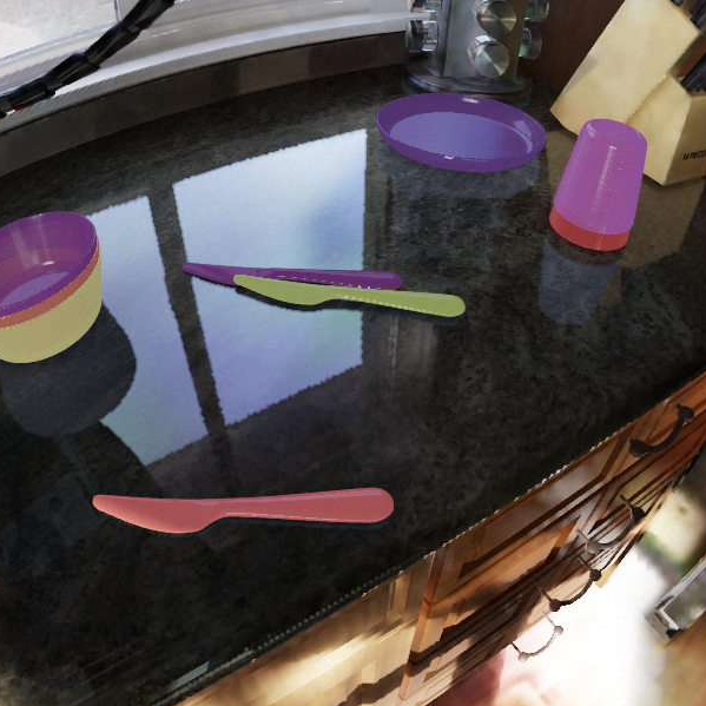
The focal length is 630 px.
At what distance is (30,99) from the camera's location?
176 millimetres

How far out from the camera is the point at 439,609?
1.714 feet

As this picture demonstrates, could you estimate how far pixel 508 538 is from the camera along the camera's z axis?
0.500 metres

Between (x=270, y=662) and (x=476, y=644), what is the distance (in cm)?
51.4

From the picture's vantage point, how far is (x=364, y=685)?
0.592m

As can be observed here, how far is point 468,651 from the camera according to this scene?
0.784m

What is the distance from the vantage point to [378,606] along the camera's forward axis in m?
0.422

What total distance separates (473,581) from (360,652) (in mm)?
123

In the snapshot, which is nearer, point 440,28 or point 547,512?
point 547,512

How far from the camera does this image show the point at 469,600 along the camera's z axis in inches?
22.59

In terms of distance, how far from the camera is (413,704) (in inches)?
32.88

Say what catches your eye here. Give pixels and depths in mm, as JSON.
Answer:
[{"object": "purple plate", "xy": [427, 134], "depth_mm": 671}, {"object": "red plastic knife", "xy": [311, 509], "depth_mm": 329}, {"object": "purple bowl", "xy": [40, 248], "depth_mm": 464}]

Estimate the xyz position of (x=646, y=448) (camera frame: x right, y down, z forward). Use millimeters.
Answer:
(263, 81, 514)

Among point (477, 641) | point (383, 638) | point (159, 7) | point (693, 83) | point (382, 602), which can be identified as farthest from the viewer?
point (477, 641)

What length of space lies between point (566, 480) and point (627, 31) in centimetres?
47.6

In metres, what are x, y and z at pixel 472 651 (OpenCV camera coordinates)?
(0.164, 0.417, 0.796)

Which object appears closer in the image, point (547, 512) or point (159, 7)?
point (159, 7)

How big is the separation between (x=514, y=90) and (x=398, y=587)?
0.639 meters
